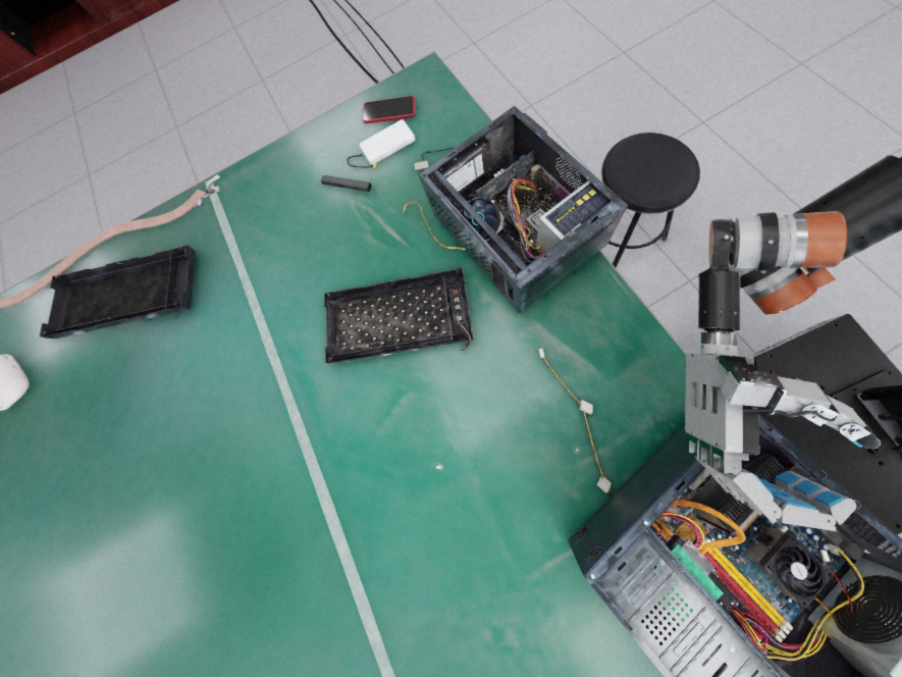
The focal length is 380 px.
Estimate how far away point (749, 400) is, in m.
0.43
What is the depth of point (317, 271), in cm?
100.5
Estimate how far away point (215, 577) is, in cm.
79.6
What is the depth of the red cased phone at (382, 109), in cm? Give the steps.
Physical span ≈ 16.1 cm
Edge pixels: (362, 113), (414, 105)
Span in the image = sqrt((414 - 362)^2 + (113 - 105)^2) = 53 px
Depth = focal length * physical span / span in the image = 380 * 16.1 / 53 = 115.4 cm
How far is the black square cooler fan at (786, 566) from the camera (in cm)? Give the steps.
Physical span ≈ 7.9 cm
Edge pixels: (772, 581), (805, 547)
Span in the image = sqrt((805 - 772)^2 + (581 - 547)^2) = 47 px
Depth = focal length * physical span / span in the image = 380 * 7.9 / 47 = 63.9 cm
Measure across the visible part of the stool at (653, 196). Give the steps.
Physical span ≈ 42.0 cm
Edge pixels: (646, 132), (658, 240)
Span in the image = sqrt((658 - 646)^2 + (240 - 132)^2) = 109 px
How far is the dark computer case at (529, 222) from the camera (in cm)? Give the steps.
Physical span ≈ 38.6 cm
Edge pixels: (451, 151), (579, 267)
Span in the image = sqrt((579 - 451)^2 + (267 - 151)^2) = 173 px
Depth = focal length * physical span / span in the image = 380 * 38.6 / 173 = 84.8 cm
